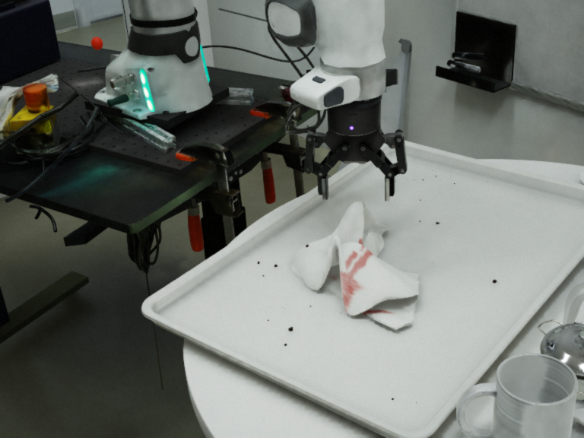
**Question:** How far away from the viewer does point (x=573, y=431) sit?
**Answer:** Its depth is about 93 cm.

**Question:** Can you measure the white towel located at (x=334, y=265) to the mug located at (x=541, y=410)?
**Answer:** Roughly 40 cm.

**Question:** What's the distance to the mug located at (x=541, y=410) from the camera position?
**Answer:** It's roughly 84 cm from the lens.

**Question:** I need the actual distance from point (x=2, y=190) to the thick cable located at (x=47, y=114), not the on-screen one.
**Answer:** My estimate is 14 cm.

**Question:** Find which of point (x=379, y=32) and point (x=391, y=29) lies farther from the camera.
**Answer:** That would be point (x=391, y=29).

**Question:** I'd like the distance from the camera to the thick cable located at (x=47, y=114).
**Answer:** I'd estimate 139 cm.

